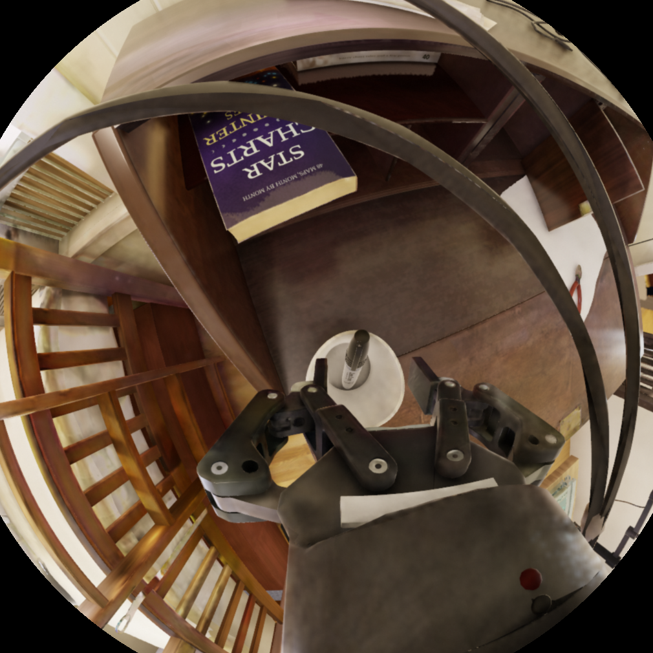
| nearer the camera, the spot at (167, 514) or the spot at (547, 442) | The spot at (547, 442) |
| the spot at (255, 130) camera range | 6.7 inches |
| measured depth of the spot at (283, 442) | 4.5 inches |
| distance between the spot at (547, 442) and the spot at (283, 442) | 4.6 inches |
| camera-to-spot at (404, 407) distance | 13.3 inches |
